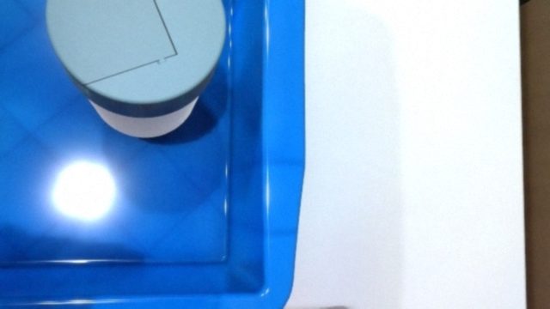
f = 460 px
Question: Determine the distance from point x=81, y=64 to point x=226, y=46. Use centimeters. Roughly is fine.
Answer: 10 centimeters

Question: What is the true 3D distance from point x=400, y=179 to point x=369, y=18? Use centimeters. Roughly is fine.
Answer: 9 centimeters

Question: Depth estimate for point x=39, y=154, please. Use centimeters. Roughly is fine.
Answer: 20 centimeters

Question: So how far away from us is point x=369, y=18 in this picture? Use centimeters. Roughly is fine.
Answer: 25 centimeters

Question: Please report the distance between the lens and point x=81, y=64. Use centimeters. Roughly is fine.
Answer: 13 centimeters

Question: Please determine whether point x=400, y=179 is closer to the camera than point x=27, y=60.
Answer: no

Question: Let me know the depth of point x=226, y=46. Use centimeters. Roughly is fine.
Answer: 22 centimeters

